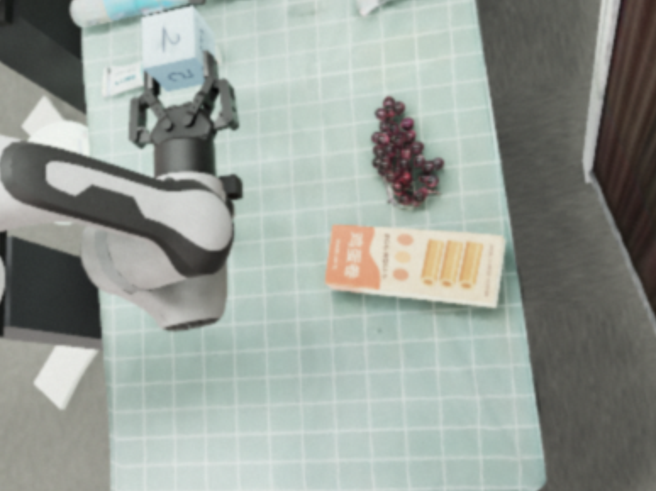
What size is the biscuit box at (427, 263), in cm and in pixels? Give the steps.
True size ~ 22.0 cm
Edges: (329, 252), (501, 272)
Apparent size = sqrt((501 - 329)**2 + (272 - 252)**2) = 173 px
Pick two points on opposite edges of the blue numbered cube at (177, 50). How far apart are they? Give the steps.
True size ~ 9.6 cm
Edges: (170, 10), (185, 87)
Apparent size = sqrt((185 - 170)**2 + (87 - 10)**2) = 78 px
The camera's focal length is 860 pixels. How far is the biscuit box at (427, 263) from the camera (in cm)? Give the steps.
Distance from the camera = focal length * true size / apparent size = 860 * 22.0 / 173 = 109.4 cm
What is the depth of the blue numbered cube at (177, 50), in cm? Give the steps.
Distance from the camera = focal length * true size / apparent size = 860 * 9.6 / 78 = 105.8 cm
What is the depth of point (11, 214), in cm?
76.1
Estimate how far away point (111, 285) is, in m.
0.93
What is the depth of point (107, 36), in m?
1.33
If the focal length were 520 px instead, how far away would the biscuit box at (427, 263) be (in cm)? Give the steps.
Distance from the camera = focal length * true size / apparent size = 520 * 22.0 / 173 = 66.1 cm
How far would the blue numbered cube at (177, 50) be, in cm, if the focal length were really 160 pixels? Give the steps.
Distance from the camera = focal length * true size / apparent size = 160 * 9.6 / 78 = 19.7 cm
